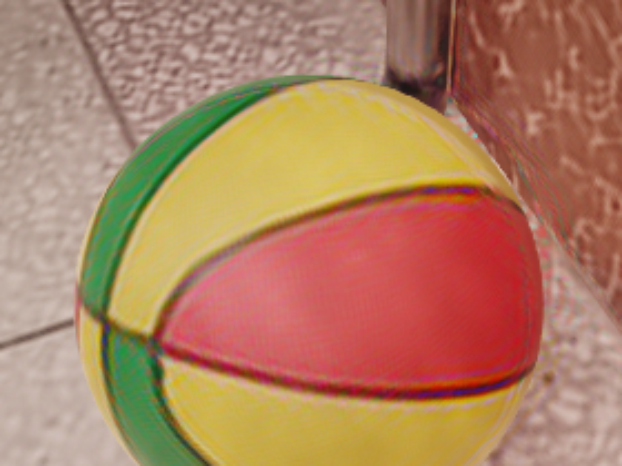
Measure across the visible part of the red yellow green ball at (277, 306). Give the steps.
Real span ≈ 19.0 cm
Edge pixels: (73, 306), (544, 306)
Span in pixels = 544 - 73 = 471 px
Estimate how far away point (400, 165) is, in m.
0.479
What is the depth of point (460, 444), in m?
0.494
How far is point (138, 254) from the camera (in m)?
0.477
